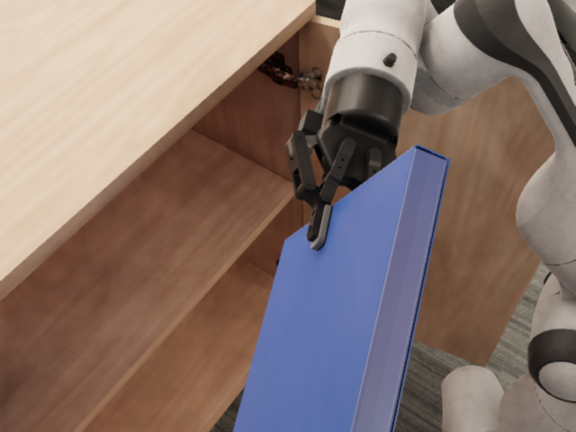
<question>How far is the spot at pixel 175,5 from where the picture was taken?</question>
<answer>884 mm</answer>
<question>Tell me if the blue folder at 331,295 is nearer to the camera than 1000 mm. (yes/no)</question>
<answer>yes</answer>
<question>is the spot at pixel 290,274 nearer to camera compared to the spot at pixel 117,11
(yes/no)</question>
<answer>yes</answer>
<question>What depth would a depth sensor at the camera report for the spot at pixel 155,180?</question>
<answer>1235 mm</answer>
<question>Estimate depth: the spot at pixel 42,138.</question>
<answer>738 mm</answer>
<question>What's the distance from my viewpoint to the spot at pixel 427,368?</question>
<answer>1481 mm</answer>
